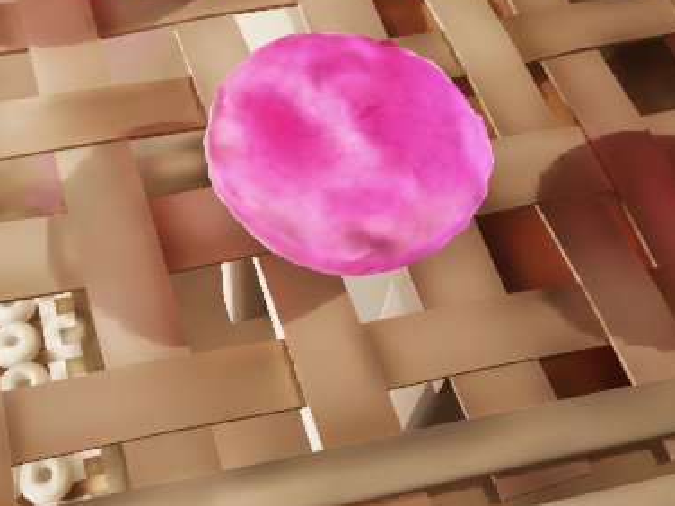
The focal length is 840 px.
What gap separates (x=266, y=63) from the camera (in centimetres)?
18.1

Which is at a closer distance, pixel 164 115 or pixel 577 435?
pixel 577 435

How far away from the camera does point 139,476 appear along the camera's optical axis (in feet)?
0.526

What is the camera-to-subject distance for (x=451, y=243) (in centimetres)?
19.2

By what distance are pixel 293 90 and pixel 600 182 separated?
7.9 cm

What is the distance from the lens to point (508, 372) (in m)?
0.177

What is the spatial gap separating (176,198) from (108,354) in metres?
0.041

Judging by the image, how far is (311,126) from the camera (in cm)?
17.4

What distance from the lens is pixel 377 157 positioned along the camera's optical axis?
172 millimetres

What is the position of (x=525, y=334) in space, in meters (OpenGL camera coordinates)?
(0.040, -0.017, -0.181)

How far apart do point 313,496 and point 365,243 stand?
0.048m

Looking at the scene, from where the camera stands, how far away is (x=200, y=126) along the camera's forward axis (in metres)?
0.204

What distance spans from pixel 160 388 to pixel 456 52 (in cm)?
11.7

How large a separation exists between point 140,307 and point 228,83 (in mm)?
51

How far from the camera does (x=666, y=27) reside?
232mm

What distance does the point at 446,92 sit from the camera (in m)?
0.183

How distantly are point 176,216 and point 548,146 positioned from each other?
91mm

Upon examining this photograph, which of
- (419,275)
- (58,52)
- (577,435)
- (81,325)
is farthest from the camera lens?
(81,325)

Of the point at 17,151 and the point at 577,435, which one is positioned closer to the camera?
the point at 577,435

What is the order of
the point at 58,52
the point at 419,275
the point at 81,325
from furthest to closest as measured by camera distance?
the point at 81,325
the point at 58,52
the point at 419,275

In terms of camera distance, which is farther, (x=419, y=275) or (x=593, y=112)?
(x=593, y=112)

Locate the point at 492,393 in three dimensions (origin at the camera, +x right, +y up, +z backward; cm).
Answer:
(3.2, -2.9, -17.4)

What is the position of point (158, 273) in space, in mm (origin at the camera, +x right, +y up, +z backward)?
(-39, -4, -182)
